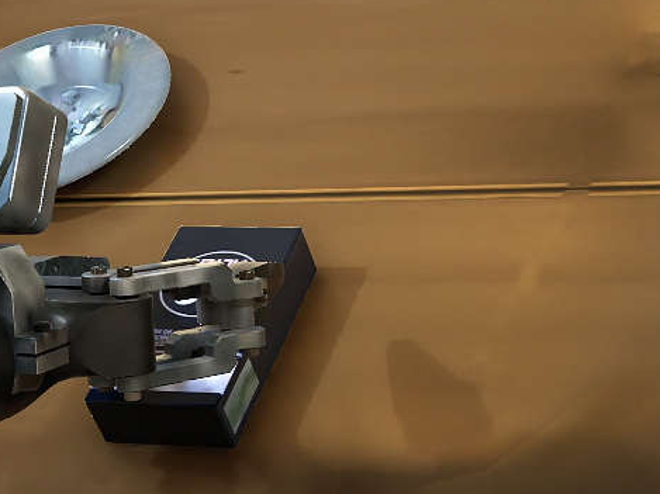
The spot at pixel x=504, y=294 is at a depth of 69.3 cm.
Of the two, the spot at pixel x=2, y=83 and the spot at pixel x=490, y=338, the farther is the spot at pixel x=2, y=83.
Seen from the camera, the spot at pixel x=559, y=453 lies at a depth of 62.7 cm.
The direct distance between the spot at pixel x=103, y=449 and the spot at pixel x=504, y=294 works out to 16.3 cm.
